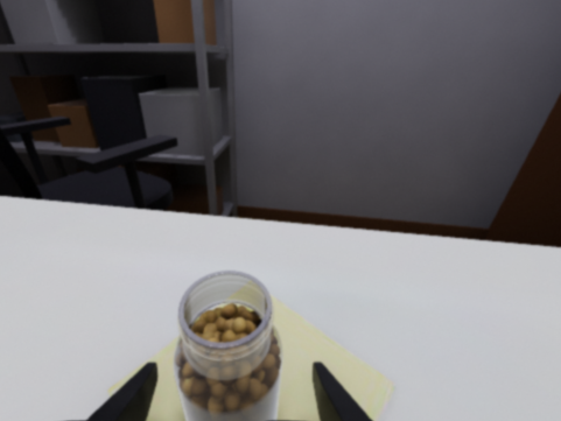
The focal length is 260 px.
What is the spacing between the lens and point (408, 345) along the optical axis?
19.2 cm

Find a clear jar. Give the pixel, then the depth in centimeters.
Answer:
[228, 395], 9.3 centimeters

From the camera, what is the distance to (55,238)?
25.1cm

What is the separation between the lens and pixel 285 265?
249mm

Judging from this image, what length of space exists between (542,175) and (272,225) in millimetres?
1674

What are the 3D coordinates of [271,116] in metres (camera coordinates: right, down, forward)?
(-0.078, -0.508, 1.350)

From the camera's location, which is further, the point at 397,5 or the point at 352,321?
the point at 397,5

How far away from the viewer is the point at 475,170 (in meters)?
1.448

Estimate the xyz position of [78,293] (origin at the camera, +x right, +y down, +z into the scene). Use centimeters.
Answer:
(-17.0, 6.7, 19.6)

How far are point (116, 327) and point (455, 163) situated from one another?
162.6 cm

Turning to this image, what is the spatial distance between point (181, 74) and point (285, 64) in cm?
53.6

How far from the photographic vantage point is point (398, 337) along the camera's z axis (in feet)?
0.645

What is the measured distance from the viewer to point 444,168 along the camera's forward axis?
145.0 centimetres

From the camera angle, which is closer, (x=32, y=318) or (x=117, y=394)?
(x=117, y=394)

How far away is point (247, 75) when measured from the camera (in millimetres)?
1254

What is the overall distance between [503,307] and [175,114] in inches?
43.04

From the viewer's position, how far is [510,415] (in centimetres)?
16.3

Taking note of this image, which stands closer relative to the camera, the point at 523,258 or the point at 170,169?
the point at 523,258
